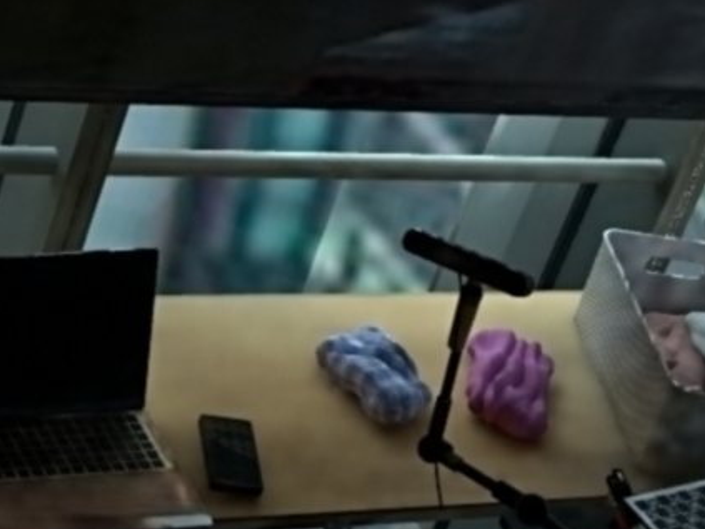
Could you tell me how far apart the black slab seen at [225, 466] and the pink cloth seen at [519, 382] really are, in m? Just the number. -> 0.54
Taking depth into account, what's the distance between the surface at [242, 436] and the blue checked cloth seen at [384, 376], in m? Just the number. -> 0.26
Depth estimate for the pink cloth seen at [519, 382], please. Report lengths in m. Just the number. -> 4.16
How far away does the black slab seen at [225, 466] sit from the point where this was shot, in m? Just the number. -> 3.81
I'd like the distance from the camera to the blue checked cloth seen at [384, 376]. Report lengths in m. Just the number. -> 4.03
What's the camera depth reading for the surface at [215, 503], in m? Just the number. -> 3.77
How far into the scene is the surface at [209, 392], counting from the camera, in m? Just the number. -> 3.96
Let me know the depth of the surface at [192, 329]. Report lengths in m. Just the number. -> 4.06
